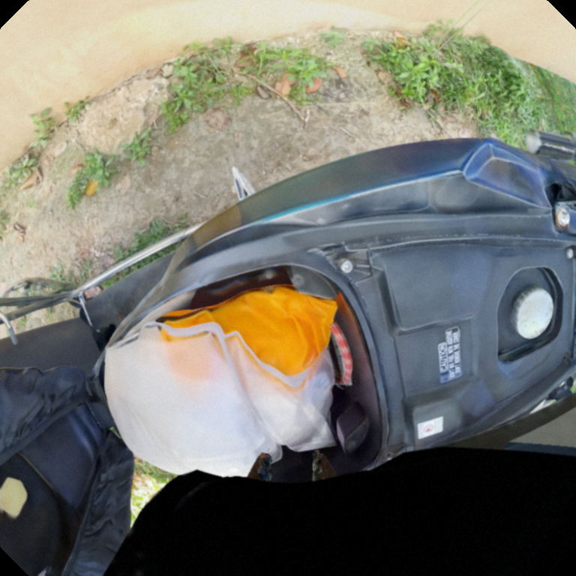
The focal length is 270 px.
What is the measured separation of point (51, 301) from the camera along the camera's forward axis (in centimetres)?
57.3

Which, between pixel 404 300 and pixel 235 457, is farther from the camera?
pixel 235 457

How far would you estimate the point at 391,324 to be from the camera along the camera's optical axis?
25.2 cm

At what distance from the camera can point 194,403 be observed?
0.795ft

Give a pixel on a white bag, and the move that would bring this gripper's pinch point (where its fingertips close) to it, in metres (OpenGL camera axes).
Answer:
(169, 377), offset (-0.125, -0.019, -0.150)

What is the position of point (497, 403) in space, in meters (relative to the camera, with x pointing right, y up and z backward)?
(0.263, -0.146, -0.240)

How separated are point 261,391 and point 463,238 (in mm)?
248

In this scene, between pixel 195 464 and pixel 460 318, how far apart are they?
33.2 centimetres

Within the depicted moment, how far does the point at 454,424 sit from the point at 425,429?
0.040 meters

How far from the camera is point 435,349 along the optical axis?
24.7 centimetres

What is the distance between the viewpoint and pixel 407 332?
0.252 meters

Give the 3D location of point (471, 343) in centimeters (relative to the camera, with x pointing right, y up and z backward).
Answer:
(19.8, -6.0, -23.7)

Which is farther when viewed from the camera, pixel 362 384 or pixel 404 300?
pixel 362 384

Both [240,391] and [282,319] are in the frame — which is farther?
[282,319]

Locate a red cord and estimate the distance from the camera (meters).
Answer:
[336,333], 0.300 meters

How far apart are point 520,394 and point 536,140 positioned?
0.295 m

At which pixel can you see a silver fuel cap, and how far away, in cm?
(530, 300), 20.8 cm

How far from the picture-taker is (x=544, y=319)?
0.678 ft

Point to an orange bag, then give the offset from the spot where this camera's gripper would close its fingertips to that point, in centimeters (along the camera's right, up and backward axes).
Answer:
[300,326], offset (1.2, 3.2, -19.5)

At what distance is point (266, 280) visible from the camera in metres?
0.334

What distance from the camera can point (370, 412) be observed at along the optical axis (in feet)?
1.039

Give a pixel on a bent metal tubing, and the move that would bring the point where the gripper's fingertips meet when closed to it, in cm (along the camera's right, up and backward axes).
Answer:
(66, 297), offset (-69.6, 4.6, -53.6)
